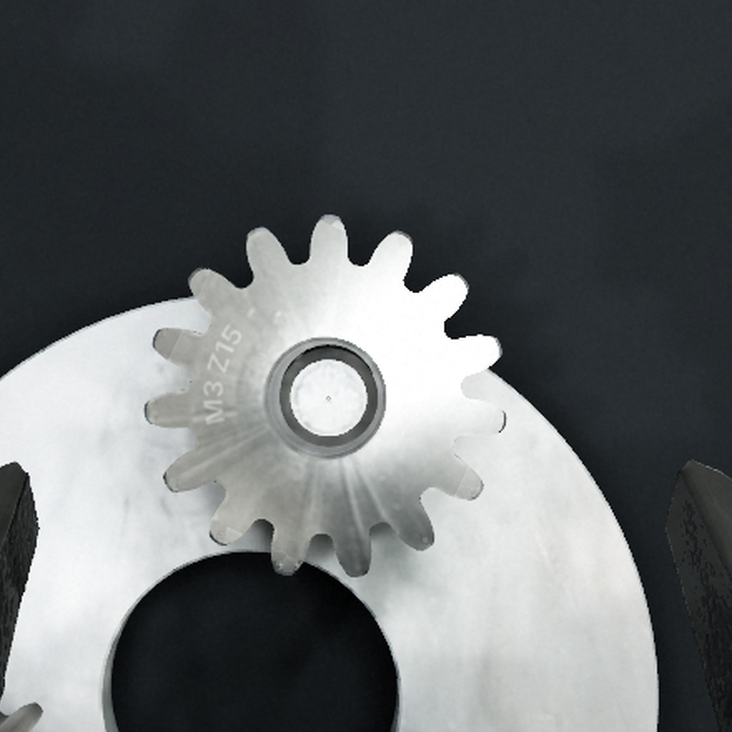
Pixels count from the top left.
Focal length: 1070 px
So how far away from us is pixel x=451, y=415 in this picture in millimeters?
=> 149 millimeters
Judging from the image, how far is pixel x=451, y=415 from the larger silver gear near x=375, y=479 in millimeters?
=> 14 millimeters
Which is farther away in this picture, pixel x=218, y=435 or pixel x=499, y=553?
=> pixel x=499, y=553
